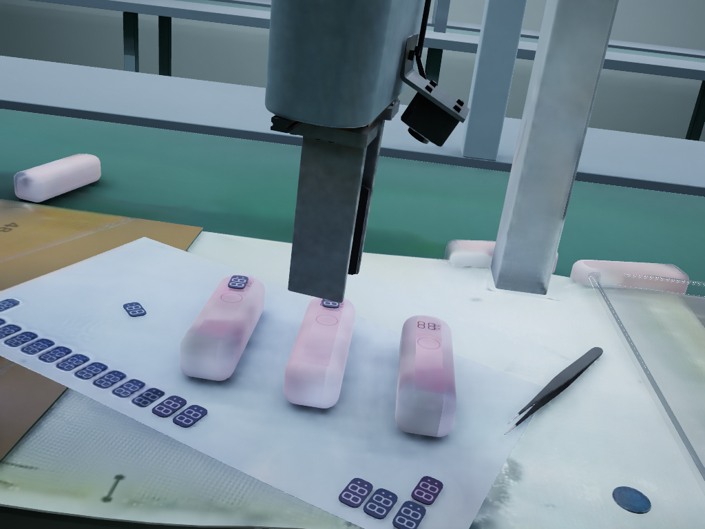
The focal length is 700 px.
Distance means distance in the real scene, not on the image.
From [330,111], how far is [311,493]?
0.166m

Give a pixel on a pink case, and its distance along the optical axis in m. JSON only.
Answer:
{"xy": [416, 375], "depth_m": 0.367}

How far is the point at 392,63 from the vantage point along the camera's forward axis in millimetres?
301

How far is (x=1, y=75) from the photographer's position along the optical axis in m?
1.085

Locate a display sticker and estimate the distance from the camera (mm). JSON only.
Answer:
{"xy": [429, 491], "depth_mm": 321}

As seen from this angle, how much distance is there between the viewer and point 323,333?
1.300ft

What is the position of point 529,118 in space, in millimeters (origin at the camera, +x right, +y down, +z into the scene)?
(127, -105, 508)

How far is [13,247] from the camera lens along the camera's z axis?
51.4cm

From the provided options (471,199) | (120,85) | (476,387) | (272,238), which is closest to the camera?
(476,387)

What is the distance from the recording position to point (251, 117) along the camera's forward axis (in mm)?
1001

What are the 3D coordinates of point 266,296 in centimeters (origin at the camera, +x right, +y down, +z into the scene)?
(-5.9, 2.2, 48.4)

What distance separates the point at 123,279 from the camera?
48.3cm

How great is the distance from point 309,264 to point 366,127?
80 mm

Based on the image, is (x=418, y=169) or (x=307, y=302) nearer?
(x=307, y=302)

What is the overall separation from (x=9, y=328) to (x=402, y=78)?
26.8 centimetres

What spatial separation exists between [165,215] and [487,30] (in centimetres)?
46.2

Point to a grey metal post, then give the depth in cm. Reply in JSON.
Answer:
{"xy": [530, 179], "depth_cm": 51.1}

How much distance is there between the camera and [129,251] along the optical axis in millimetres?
525

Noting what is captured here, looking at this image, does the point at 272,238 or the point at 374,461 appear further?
the point at 272,238

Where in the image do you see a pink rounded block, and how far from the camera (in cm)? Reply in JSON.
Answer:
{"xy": [222, 346], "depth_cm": 37.4}

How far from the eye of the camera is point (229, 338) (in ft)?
1.249
